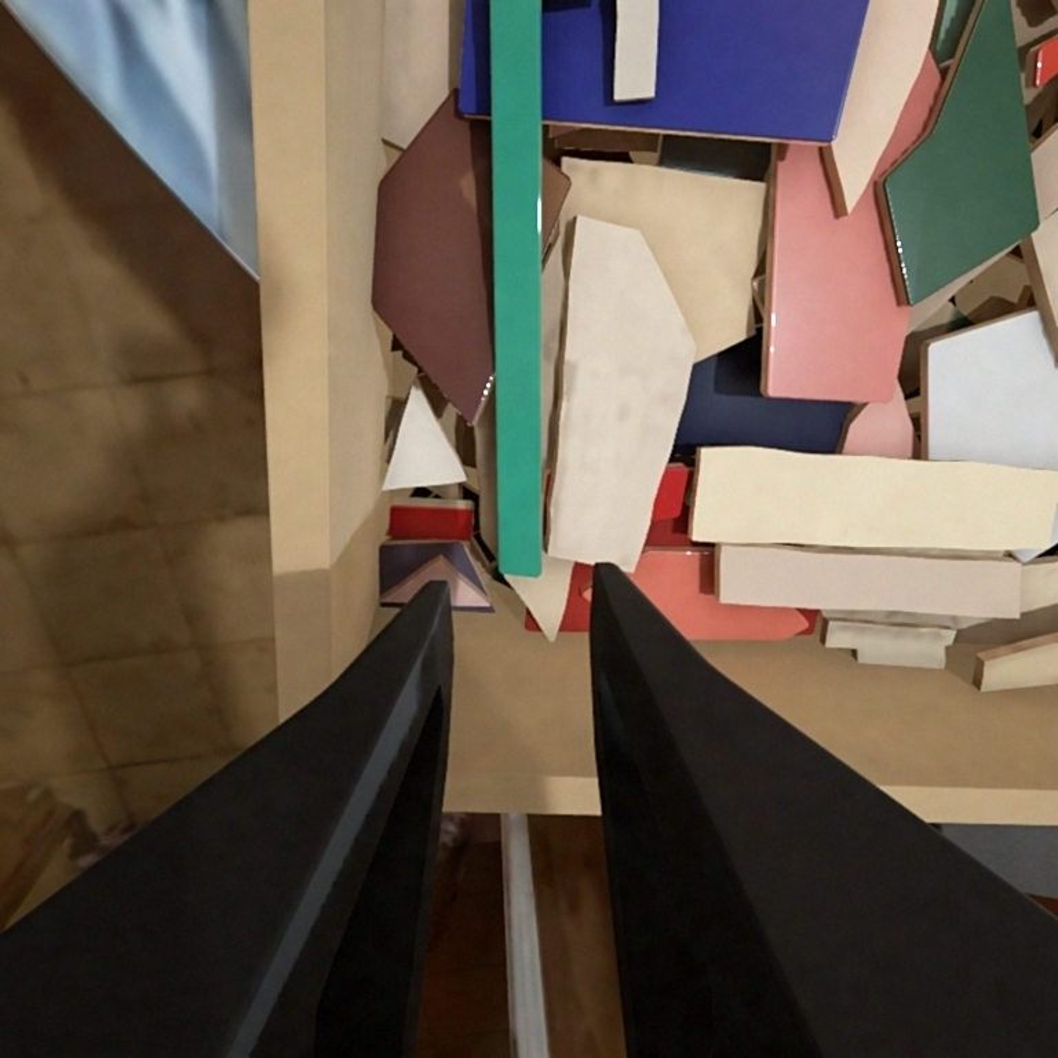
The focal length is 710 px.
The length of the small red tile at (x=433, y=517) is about 2.0 cm.
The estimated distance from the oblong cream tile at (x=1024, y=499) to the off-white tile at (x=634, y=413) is 9.4 cm.
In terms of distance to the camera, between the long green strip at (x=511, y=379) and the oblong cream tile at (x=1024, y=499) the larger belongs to the oblong cream tile.
